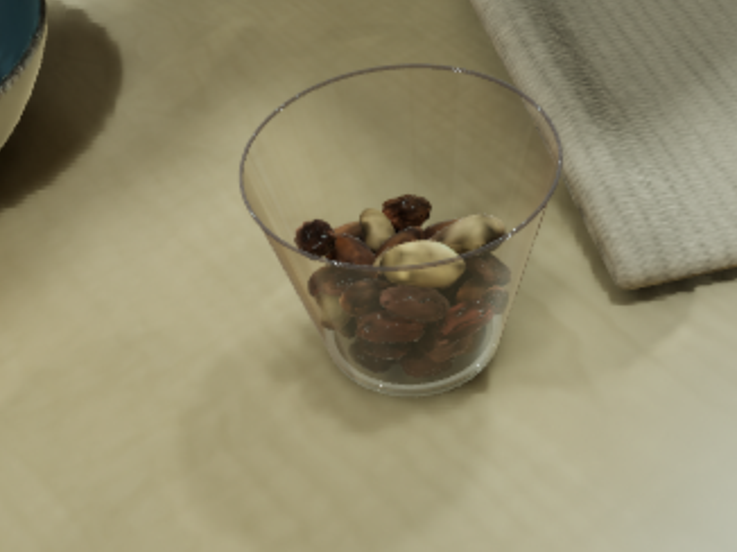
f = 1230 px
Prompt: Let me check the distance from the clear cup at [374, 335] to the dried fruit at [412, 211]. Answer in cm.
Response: 5.7

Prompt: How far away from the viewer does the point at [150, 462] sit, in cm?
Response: 35.4

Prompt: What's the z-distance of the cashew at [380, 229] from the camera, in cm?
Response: 37.3

